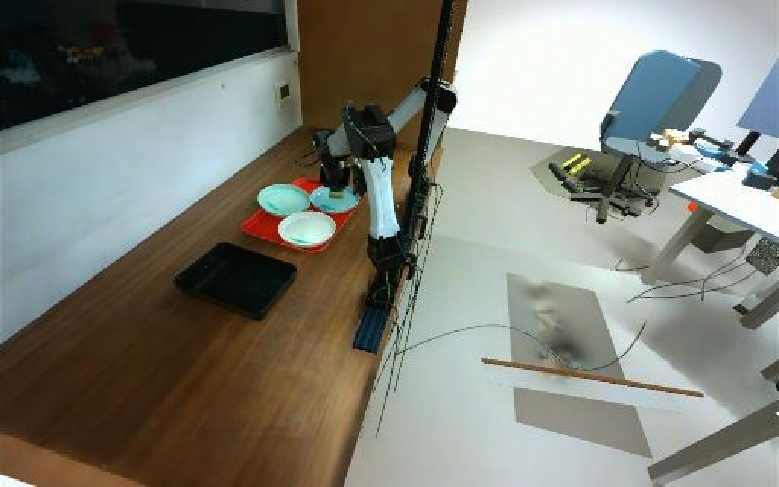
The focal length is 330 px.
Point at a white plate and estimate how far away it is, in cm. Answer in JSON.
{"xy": [295, 232], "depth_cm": 108.7}
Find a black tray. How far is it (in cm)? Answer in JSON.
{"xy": [263, 283], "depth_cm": 89.7}
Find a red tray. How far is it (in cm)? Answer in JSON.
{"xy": [253, 227], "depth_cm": 109.3}
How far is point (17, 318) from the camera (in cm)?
73.7
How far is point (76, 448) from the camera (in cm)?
58.1
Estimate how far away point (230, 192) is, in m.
1.250
